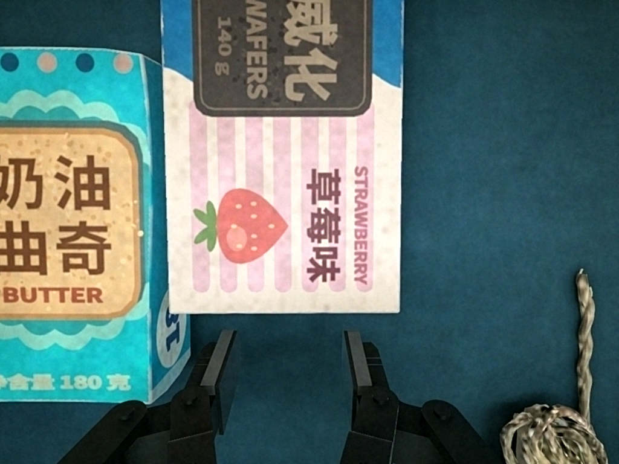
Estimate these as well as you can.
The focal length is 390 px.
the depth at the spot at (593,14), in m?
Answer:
The spot at (593,14) sits 0.198 m from the camera.
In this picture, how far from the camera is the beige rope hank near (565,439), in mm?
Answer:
The distance from the camera to the beige rope hank near (565,439) is 192 mm.
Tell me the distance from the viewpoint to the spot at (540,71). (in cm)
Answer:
Relative to the camera, the spot at (540,71) sits at a depth of 20.0 cm.
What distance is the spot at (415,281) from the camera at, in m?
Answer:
The spot at (415,281) has a depth from the camera of 0.207 m.
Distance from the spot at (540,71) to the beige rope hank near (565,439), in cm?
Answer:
The 3D distance between the beige rope hank near (565,439) and the spot at (540,71) comes to 18.6 cm.
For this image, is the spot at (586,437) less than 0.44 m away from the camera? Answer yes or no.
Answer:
Yes.
